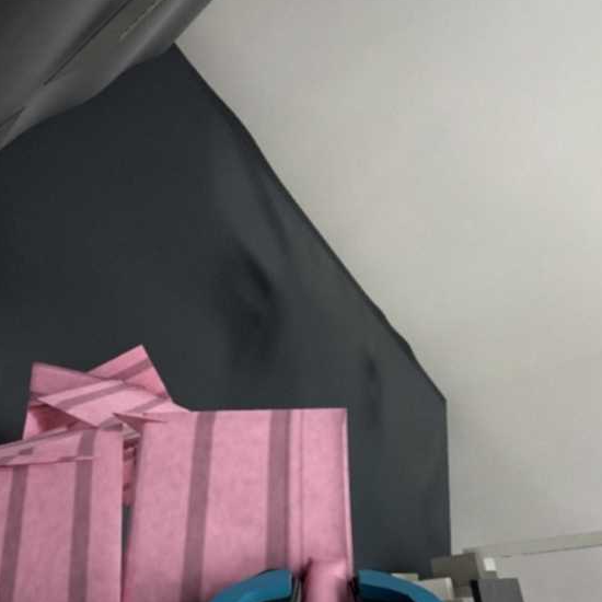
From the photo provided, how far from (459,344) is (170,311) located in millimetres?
841

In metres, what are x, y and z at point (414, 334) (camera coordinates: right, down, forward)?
(0.306, 0.091, 1.244)

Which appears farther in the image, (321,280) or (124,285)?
(321,280)

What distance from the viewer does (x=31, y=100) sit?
0.47 metres

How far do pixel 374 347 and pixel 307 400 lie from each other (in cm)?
34.9

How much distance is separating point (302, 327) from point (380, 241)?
339 mm

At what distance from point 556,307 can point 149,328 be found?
94.6cm

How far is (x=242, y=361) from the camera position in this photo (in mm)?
727

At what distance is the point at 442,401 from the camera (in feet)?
4.35

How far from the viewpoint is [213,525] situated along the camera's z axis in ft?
0.48

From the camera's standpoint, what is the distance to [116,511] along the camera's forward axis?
155 millimetres

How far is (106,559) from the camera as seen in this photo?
0.15 meters

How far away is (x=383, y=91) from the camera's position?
0.92 m

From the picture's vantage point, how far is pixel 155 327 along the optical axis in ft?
2.04

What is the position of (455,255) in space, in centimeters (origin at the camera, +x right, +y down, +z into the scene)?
(36.4, -10.6, 108.3)

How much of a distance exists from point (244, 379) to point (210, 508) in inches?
22.55

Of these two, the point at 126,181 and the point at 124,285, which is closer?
the point at 124,285

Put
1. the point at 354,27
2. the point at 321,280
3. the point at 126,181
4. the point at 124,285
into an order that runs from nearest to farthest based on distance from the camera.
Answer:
the point at 124,285
the point at 126,181
the point at 354,27
the point at 321,280

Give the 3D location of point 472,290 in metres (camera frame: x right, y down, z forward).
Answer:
(0.419, -0.025, 1.126)

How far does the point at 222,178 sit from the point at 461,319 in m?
0.69

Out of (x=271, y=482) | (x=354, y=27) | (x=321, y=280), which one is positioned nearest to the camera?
(x=271, y=482)

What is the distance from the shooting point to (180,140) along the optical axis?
0.83m

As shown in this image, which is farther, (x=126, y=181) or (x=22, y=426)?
(x=126, y=181)
